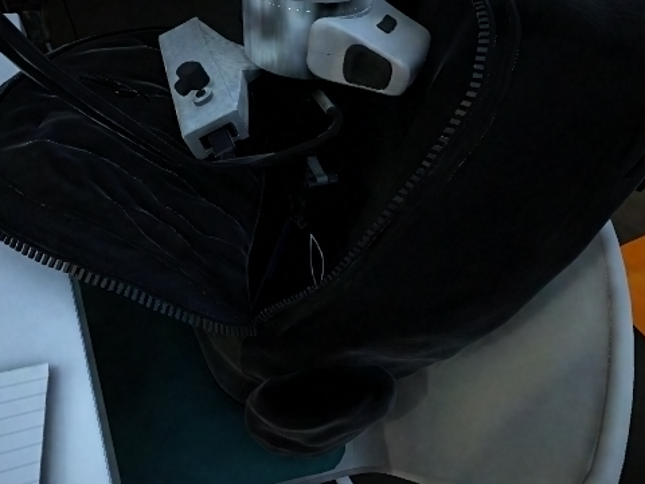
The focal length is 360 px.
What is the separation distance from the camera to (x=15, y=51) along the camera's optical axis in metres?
0.101

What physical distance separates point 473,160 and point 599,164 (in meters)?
0.044

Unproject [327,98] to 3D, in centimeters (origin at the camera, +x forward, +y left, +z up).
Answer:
(25.1, -0.2, 9.9)

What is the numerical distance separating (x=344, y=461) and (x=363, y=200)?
29.0 centimetres

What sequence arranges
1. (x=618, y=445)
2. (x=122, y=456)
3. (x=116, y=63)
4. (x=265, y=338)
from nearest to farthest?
(x=618, y=445), (x=265, y=338), (x=116, y=63), (x=122, y=456)

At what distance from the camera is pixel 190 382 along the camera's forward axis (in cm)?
43.2

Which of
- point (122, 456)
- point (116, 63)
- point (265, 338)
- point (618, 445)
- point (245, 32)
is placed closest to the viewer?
point (618, 445)

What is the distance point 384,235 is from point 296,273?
0.367 meters

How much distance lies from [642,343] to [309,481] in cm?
132.2

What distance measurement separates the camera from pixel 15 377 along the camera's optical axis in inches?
6.21

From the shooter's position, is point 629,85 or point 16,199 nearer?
point 629,85

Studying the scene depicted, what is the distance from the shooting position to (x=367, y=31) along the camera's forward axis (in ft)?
0.736

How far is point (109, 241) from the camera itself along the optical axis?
0.171 metres

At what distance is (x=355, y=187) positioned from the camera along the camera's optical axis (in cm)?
37.3

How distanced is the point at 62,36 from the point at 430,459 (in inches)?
83.41

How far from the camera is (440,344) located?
218 millimetres

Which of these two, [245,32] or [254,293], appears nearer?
[245,32]

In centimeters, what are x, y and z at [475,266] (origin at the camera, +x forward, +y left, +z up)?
(16.1, -6.5, -1.1)

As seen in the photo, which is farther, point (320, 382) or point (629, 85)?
point (320, 382)

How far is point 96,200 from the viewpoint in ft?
0.576

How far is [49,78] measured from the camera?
109mm

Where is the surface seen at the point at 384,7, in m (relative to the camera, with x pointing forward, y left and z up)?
(0.250, -0.041, 0.159)

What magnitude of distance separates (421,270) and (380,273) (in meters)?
0.018
